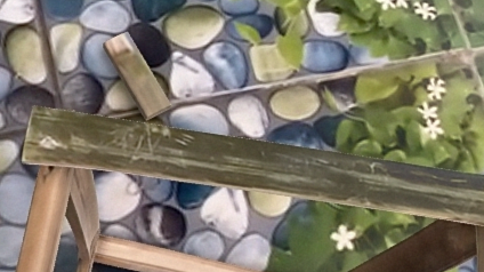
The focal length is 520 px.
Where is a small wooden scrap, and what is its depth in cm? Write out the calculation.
Position in the image: (130, 70)
Opposite edges: (114, 37), (159, 114)
Size in the image = sqrt((159 - 114)^2 + (114 - 37)^2) = 89 px
Real size: about 8.0 cm
Depth = focal length * real size / size in the image = 520 * 8.0 / 89 = 46.7 cm
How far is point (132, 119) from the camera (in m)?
0.459
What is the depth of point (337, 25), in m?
0.509
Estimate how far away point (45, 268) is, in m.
0.205
